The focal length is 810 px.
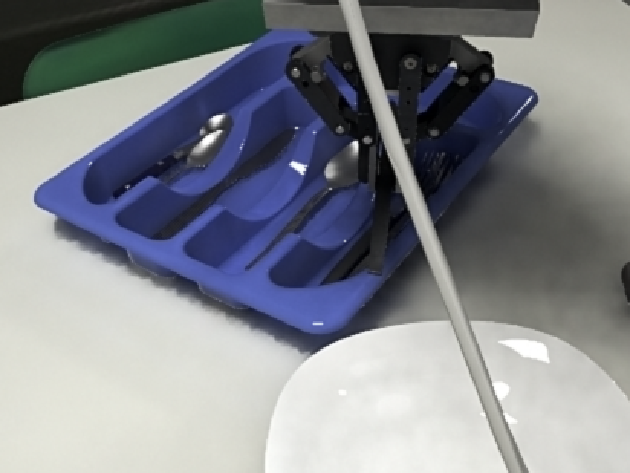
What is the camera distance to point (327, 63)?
0.786 m

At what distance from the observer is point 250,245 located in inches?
24.81

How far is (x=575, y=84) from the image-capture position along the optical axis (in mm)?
803

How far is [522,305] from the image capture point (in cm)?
57.1

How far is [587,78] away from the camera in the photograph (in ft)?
2.662

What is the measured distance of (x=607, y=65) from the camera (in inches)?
32.73

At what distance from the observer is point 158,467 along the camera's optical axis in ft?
1.567

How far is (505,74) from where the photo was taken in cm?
82.6

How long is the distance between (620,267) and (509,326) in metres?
0.142

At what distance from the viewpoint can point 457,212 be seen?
655 millimetres

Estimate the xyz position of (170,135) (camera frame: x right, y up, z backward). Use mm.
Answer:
(-129, 90, -724)

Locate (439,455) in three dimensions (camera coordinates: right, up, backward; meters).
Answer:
(0.072, -0.127, -0.474)

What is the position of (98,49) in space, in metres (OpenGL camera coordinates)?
(-0.235, 0.203, -0.877)

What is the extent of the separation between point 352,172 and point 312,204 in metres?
0.065

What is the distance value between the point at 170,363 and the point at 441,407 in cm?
18.0

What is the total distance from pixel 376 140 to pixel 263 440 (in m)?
0.201

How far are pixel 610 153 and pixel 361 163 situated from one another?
0.924 feet

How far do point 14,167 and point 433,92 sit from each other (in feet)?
1.283
